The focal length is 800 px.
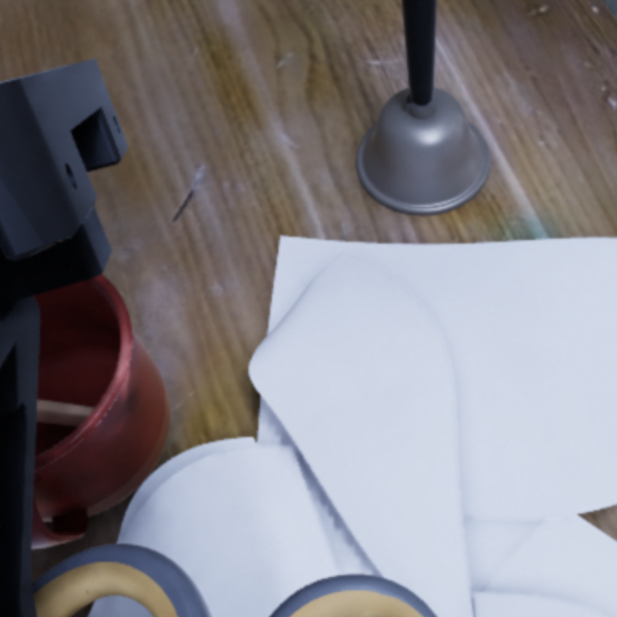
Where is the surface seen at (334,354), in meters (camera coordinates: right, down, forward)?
(0.012, 0.020, 0.350)

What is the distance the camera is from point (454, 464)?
1.087ft

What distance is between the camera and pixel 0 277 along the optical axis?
11.7 centimetres

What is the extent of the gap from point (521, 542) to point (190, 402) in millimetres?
163

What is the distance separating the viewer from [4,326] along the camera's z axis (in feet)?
0.379

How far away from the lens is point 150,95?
485 millimetres

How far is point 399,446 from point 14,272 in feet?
0.771

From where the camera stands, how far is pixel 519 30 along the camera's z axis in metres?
0.476

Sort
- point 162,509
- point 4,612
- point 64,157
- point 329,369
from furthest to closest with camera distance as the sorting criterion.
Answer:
point 329,369, point 162,509, point 4,612, point 64,157

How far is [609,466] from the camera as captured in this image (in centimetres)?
32.9

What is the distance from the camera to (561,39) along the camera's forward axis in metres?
0.468

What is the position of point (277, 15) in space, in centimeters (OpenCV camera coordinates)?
(-1.7, -18.0, 50.6)

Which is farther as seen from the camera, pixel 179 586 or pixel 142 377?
pixel 142 377

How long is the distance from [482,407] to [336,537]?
0.279ft

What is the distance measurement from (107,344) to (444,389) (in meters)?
0.160

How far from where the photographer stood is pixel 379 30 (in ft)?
1.607

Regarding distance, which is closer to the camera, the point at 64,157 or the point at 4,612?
the point at 64,157
